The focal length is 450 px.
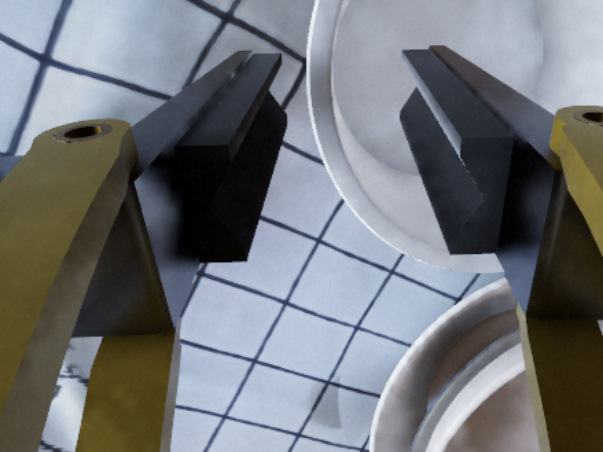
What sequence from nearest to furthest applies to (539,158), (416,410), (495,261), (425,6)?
(539,158), (495,261), (425,6), (416,410)

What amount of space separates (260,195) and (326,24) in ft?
0.224

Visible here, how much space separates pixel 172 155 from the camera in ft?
0.210

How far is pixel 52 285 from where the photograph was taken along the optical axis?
30 mm

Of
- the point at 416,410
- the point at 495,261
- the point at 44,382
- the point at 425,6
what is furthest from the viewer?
the point at 416,410

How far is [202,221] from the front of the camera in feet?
0.233

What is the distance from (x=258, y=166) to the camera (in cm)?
9.4

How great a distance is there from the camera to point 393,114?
0.210m

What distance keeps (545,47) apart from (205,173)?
0.674ft

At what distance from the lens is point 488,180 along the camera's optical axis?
64 mm

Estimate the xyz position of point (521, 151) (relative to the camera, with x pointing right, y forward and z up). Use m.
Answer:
(0.030, 0.058, 0.010)

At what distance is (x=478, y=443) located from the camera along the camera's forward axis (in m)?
0.268

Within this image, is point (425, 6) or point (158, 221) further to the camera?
point (425, 6)

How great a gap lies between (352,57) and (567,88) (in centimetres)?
10.2

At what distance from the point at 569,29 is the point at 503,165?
0.174 m

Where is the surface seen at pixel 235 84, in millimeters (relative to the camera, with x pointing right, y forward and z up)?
(-13, 93, 29)

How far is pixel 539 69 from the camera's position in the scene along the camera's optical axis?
208 millimetres

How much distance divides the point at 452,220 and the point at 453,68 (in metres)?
0.040

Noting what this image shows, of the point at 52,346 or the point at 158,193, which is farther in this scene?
the point at 158,193

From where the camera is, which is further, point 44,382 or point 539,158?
point 539,158

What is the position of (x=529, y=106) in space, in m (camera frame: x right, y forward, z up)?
(0.037, 0.068, 0.019)

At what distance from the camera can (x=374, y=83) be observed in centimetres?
20.4
